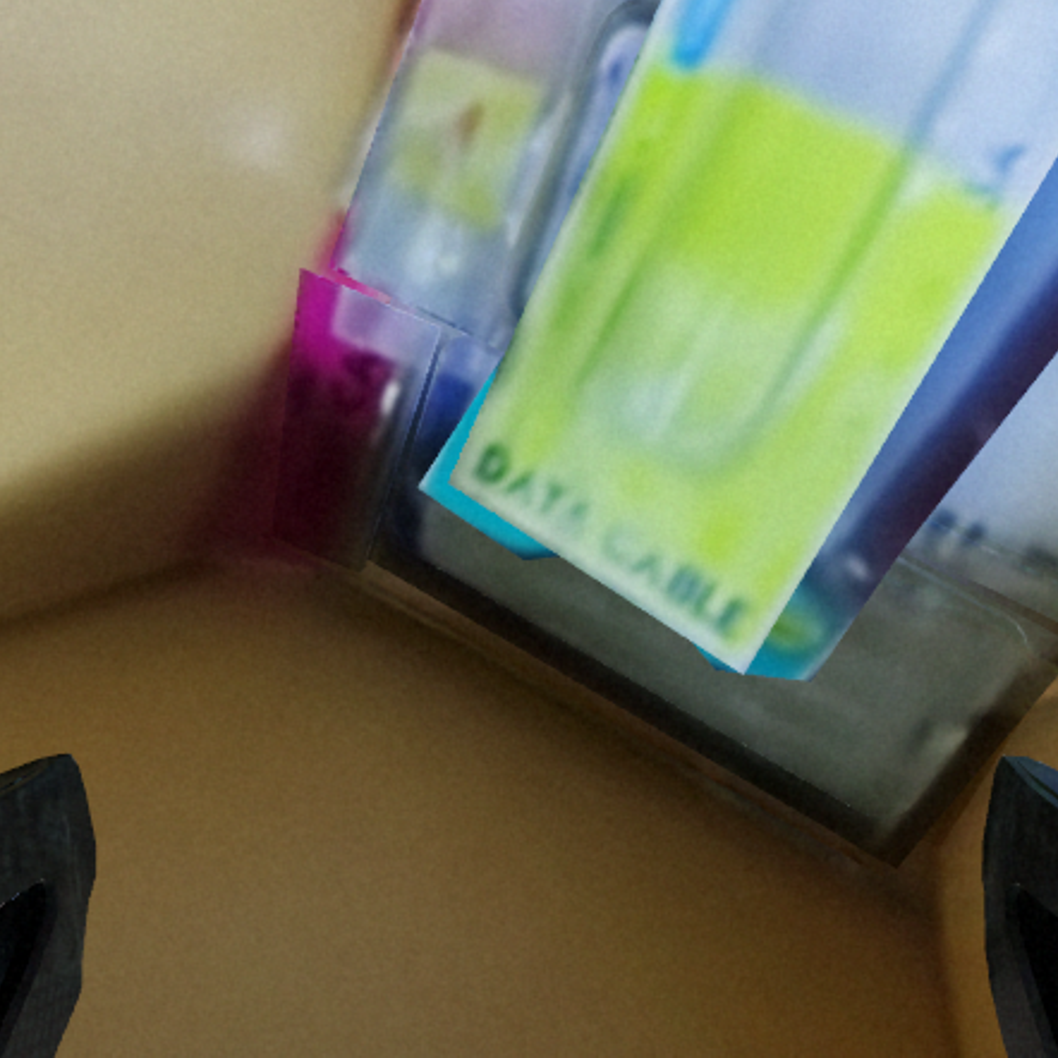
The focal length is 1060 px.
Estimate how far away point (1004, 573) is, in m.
0.226
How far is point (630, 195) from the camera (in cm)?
21.4
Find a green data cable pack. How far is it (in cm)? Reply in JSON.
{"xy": [700, 307], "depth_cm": 21.5}
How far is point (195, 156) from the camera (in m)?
0.209
